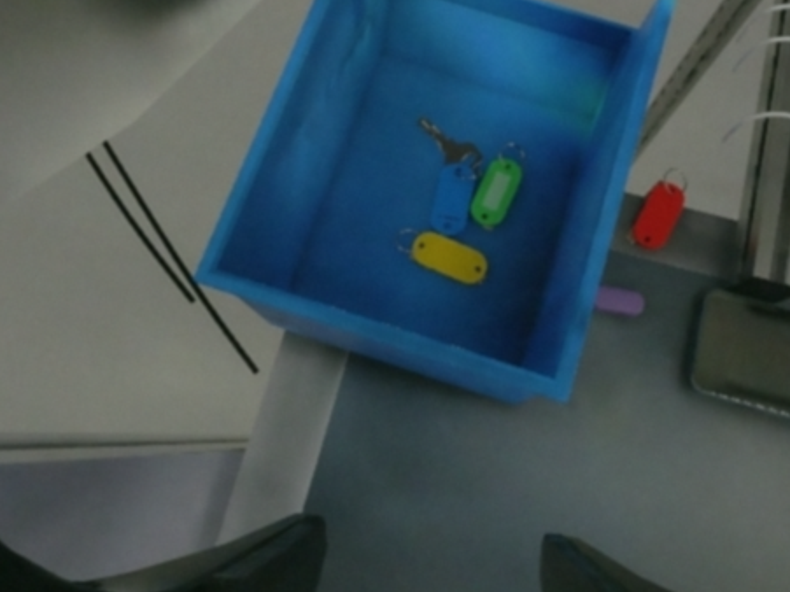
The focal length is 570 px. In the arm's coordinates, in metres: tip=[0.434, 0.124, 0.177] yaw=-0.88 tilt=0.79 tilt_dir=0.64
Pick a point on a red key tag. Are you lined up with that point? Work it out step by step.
Red key tag: at (668, 209)
Going straight down, the gripper lands at: (422, 474)
Error right in the image ≈ 0.147 m
Error up in the image ≈ 0.175 m
Image right, in the arm's axes = (cos(yaw), sin(yaw)) = (cos(-0.88), sin(-0.88)) = (0.637, -0.771)
Image up, in the arm's axes = (-sin(yaw), cos(yaw)) = (0.771, 0.637)
Move = error right × image right + error up × image up = 0.147 × (0.637, -0.771) + 0.175 × (0.771, 0.637) = (0.229, -0.002) m
Target = tip + move = (0.434, 0.124) + (0.229, -0.002) = (0.663, 0.122) m
Length of the move = √(0.229² + (-0.002)²) = 0.229 m
Lined up (within 0.02 m)? 0.229 ≥ 0.02, so no
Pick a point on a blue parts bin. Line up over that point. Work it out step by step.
Blue parts bin: at (335, 163)
Going straight down, the gripper lands at: (422, 474)
Error right in the image ≈ -0.068 m
Error up in the image ≈ 0.190 m
Image right, in the arm's axes = (cos(yaw), sin(yaw)) = (cos(-0.88), sin(-0.88)) = (0.637, -0.771)
Image up, in the arm's axes = (-sin(yaw), cos(yaw)) = (0.771, 0.637)
Move = error right × image right + error up × image up = -0.068 × (0.637, -0.771) + 0.190 × (0.771, 0.637) = (0.103, 0.173) m
Target = tip + move = (0.434, 0.124) + (0.103, 0.173) = (0.537, 0.297) m
Length of the move = √(0.103² + 0.173²) = 0.201 m
Lined up before the move (within 0.02 m)? 0.201 ≥ 0.02, so no
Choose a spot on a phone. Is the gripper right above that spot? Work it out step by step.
Phone: at (775, 345)
Going straight down, the gripper lands at: (422, 474)
Error right in the image ≈ 0.209 m
Error up in the image ≈ 0.089 m
Image right, in the arm's axes = (cos(yaw), sin(yaw)) = (cos(-0.88), sin(-0.88)) = (0.637, -0.771)
Image up, in the arm's axes = (-sin(yaw), cos(yaw)) = (0.771, 0.637)
Move = error right × image right + error up × image up = 0.209 × (0.637, -0.771) + 0.089 × (0.771, 0.637) = (0.202, -0.104) m
Target = tip + move = (0.434, 0.124) + (0.202, -0.104) = (0.636, 0.020) m
Length of the move = √(0.202² + (-0.104)²) = 0.227 m
Lined up (within 0.02 m)? 0.227 ≥ 0.02, so no
